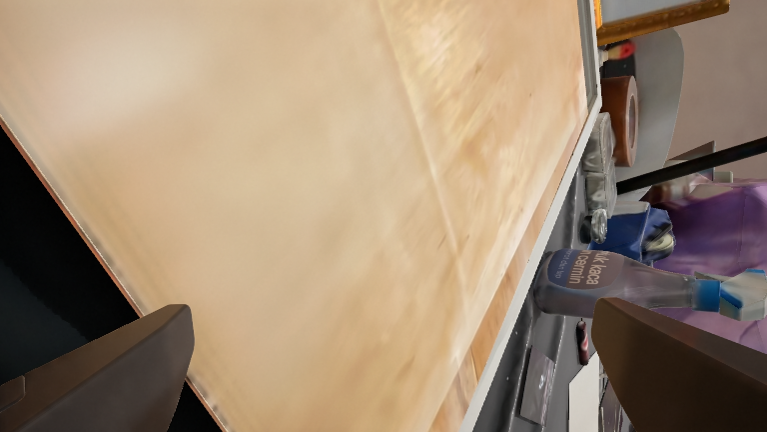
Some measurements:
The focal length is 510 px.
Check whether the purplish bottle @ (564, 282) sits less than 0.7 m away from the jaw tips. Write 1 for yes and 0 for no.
1
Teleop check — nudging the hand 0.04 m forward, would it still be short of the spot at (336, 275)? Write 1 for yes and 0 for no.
1
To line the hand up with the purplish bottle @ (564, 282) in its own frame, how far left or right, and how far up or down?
To center the purplish bottle @ (564, 282) on the tool axis, the gripper moves 0.197 m to the right and 0.172 m down.
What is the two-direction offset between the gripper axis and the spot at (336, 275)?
The in-plane displacement from the gripper axis to the spot at (336, 275) amounts to 0.018 m to the left and 0.035 m down.
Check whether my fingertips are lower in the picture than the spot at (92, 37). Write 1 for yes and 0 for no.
1.
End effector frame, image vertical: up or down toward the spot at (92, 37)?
Up in the wrist-cam view.
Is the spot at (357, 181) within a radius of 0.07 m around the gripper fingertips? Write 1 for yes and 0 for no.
0
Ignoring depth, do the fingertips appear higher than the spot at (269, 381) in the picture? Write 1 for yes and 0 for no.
1.
